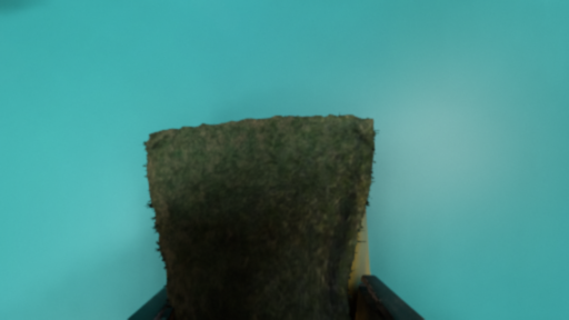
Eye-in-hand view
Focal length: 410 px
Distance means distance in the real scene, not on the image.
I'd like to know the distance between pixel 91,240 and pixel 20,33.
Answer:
7.3 cm
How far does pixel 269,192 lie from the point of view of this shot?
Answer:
8.7 cm
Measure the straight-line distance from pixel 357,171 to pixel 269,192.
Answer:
2.0 cm
